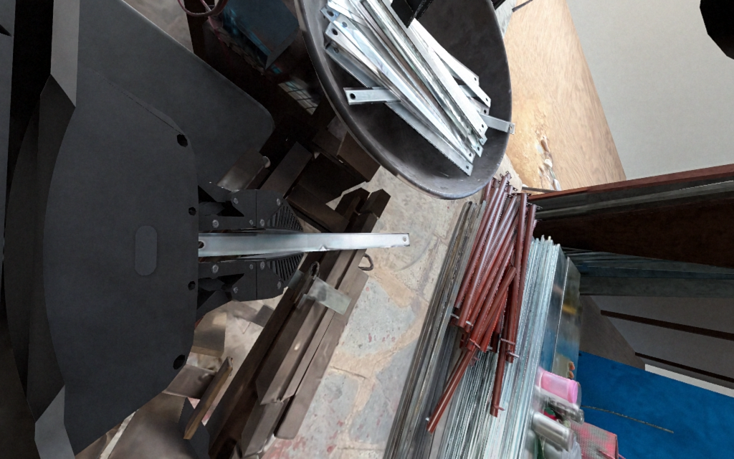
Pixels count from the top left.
Q: Please report how much more distance separates the camera from the silver cylinder at x=560, y=438 than from the point at x=337, y=439. Report lengths in cm.
A: Around 17.1 cm deeper.
Q: Say which is nearer to the lens: the metal strip at x=404, y=35 or the point at x=86, y=27.
A: The nearer one is the metal strip at x=404, y=35.
Q: whether the point at x=95, y=2 is farther from the viewer than the point at x=279, y=378
A: yes
Q: does the point at x=444, y=144 exceed 10 cm in distance from the camera
A: yes
